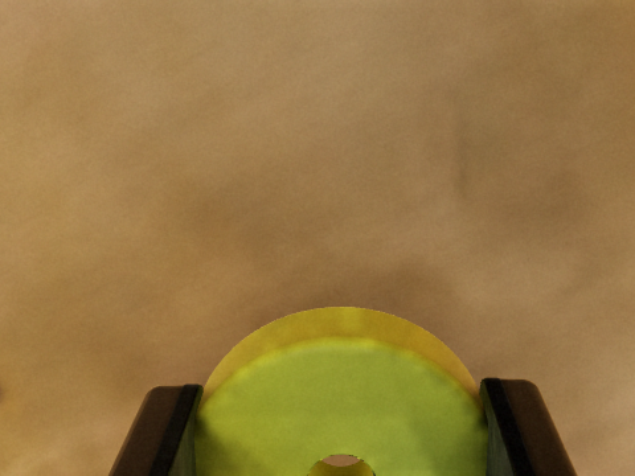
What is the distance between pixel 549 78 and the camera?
0.405 feet

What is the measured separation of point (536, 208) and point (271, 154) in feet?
0.14

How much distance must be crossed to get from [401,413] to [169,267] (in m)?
0.06

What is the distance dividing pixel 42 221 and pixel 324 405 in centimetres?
6.8

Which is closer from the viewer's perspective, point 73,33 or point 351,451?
point 351,451

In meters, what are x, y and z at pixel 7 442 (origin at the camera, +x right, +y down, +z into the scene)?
(-0.055, 0.037, 0.149)

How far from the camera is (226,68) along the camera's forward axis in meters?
0.12

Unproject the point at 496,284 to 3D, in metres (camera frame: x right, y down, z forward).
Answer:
(0.030, 0.008, 0.135)

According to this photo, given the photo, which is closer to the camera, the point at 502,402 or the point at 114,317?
the point at 502,402

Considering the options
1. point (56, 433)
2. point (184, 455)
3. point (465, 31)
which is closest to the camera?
point (184, 455)

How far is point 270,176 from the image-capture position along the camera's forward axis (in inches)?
5.14

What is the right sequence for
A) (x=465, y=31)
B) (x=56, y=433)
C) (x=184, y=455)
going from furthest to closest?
(x=56, y=433) → (x=465, y=31) → (x=184, y=455)

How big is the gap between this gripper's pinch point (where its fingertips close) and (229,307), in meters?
0.04

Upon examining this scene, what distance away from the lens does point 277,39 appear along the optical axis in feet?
0.41

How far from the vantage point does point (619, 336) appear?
5.39 inches

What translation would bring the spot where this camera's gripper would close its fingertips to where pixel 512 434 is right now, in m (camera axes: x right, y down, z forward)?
(0.016, -0.006, -0.019)

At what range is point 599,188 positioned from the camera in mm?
129

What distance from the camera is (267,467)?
0.09m

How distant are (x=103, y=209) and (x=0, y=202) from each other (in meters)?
0.02

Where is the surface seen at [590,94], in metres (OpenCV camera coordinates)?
(0.042, -0.022, 0.124)

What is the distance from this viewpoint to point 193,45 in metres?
0.12

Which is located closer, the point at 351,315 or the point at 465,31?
the point at 351,315

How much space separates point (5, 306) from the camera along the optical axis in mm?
140

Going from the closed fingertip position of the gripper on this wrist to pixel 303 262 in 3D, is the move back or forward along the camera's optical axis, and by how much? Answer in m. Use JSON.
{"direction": "forward", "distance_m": 0.036}

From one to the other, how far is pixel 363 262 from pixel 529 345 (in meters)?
0.03

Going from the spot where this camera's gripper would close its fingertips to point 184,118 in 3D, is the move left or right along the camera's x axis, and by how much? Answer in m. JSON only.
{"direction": "left", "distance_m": 0.024}

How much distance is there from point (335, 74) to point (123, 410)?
70 mm
